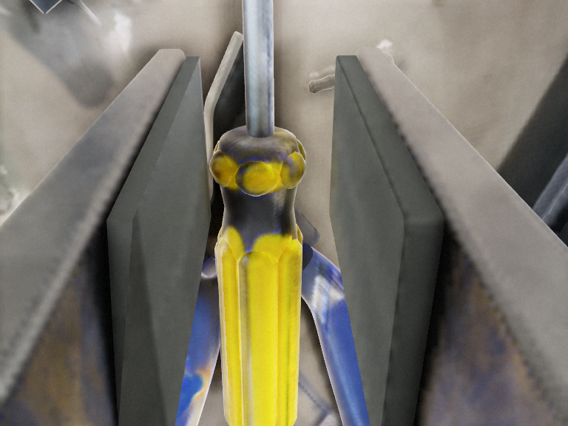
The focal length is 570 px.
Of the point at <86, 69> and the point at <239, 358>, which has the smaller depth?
It looks like the point at <86, 69> is nearer.
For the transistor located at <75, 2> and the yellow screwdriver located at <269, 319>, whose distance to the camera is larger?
The yellow screwdriver is further.
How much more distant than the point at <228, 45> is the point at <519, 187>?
5.7 cm farther.
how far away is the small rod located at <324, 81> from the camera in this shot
It's about 11.1 cm away.
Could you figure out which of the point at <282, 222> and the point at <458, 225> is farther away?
The point at <282, 222> is more distant.
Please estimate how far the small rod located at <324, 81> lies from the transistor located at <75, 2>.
Best guess: 4.7 cm.
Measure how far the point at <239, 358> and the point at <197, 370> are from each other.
It's about 1.0 cm.
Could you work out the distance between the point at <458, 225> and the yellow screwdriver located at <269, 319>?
Best guess: 7.0 cm.
